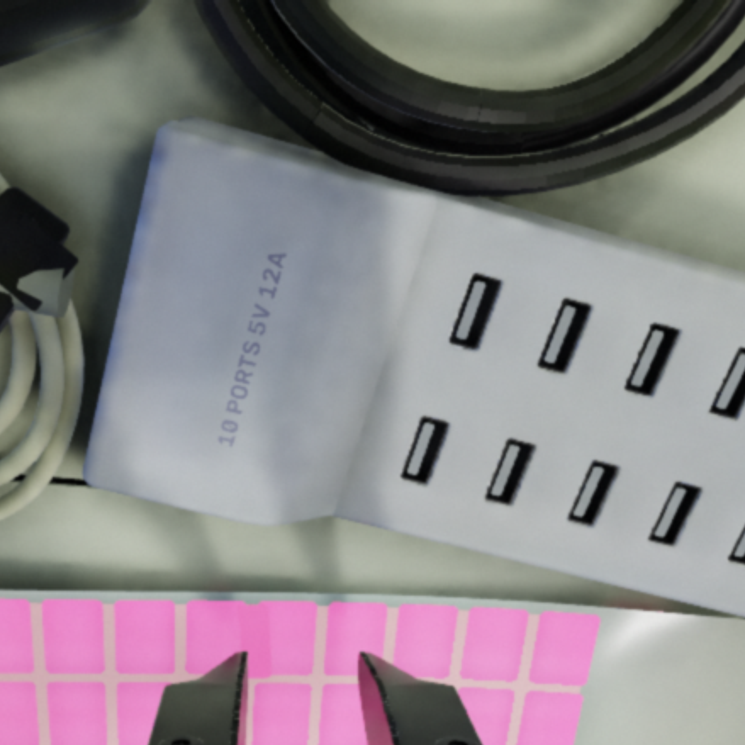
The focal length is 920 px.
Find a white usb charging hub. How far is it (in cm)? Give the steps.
Pixel: (638, 392)
Endpoints: (436, 541), (517, 207)
Apparent span = √((517 - 436)² + (541 - 207)²) = 344 px
Real span ≈ 6.1 cm
Depth = focal length × real span / apparent span = 920 × 6.1 / 344 = 16.3 cm
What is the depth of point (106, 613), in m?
0.19
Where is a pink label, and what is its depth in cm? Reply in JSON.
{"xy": [252, 623], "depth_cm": 19.7}
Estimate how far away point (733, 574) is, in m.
0.17
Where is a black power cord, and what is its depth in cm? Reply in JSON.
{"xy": [484, 136], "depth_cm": 15.8}
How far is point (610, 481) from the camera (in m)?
0.17
